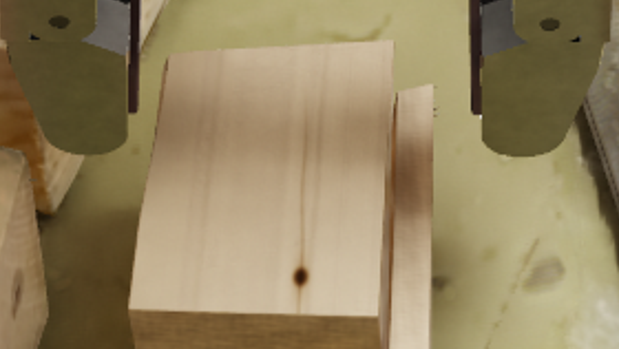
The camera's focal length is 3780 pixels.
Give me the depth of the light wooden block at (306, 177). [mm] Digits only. 952
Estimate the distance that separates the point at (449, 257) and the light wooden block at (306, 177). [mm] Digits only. 86
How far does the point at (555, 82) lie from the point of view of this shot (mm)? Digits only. 916
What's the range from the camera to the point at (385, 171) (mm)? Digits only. 953
